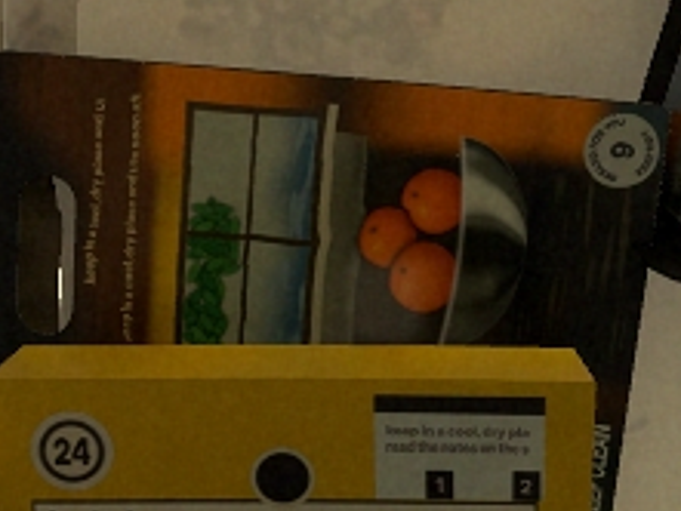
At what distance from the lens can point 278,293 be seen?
0.234 meters

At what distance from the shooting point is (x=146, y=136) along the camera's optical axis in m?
0.229

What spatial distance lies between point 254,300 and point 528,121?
0.210 feet

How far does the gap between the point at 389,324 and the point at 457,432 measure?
0.285ft

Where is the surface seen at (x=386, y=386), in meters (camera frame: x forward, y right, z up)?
(0.148, 0.006, -0.017)

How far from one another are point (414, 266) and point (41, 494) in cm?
10.1

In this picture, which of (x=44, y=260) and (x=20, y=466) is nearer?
(x=20, y=466)

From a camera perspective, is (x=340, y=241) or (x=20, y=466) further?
(x=340, y=241)

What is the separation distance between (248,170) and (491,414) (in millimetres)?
97

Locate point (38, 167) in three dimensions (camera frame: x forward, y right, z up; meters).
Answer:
(0.231, -0.058, 0.017)

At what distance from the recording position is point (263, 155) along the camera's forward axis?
0.229 m

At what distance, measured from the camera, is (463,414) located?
0.148 meters

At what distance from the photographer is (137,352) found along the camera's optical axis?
162mm

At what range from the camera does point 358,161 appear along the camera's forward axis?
0.751 feet

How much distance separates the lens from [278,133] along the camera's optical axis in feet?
0.749

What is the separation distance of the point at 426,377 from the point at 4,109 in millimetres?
118

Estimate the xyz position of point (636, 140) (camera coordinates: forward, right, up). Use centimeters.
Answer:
(22.7, 5.7, 2.2)

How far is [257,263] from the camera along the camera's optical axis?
0.765 ft

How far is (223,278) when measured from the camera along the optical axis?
0.234 meters

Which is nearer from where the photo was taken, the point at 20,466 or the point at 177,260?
the point at 20,466
